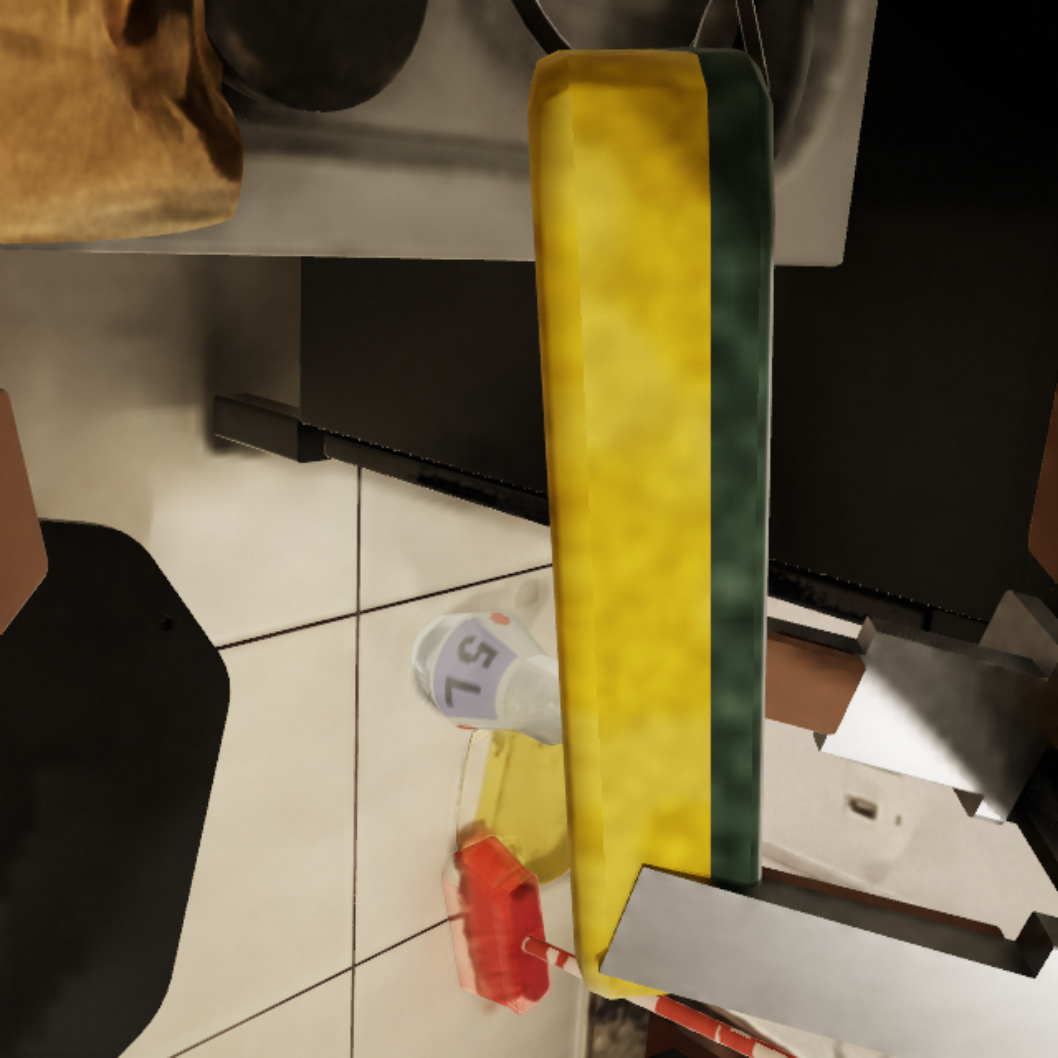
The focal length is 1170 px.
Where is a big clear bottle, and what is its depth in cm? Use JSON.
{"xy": [470, 667], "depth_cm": 142.3}
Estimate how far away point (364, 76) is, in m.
0.319
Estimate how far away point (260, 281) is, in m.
1.242
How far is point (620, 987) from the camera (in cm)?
14.2
